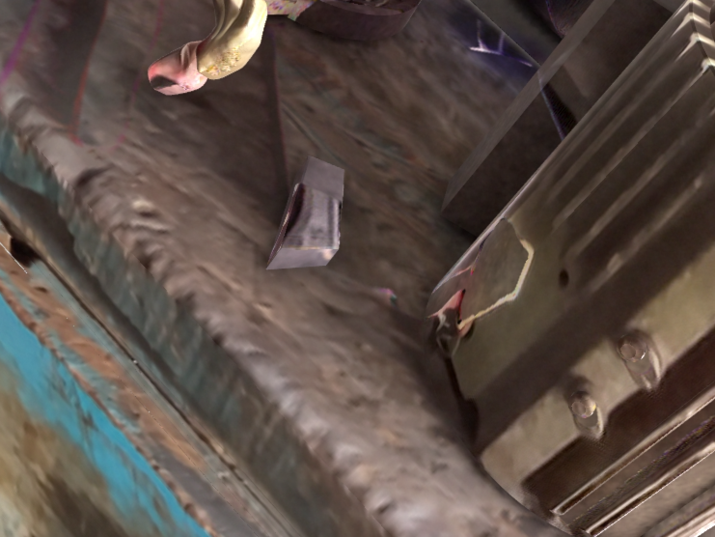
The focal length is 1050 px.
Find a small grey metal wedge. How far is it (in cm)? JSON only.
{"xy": [291, 247], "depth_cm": 32.4}
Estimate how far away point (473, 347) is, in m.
0.309
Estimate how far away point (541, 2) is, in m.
0.502
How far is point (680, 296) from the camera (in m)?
0.256
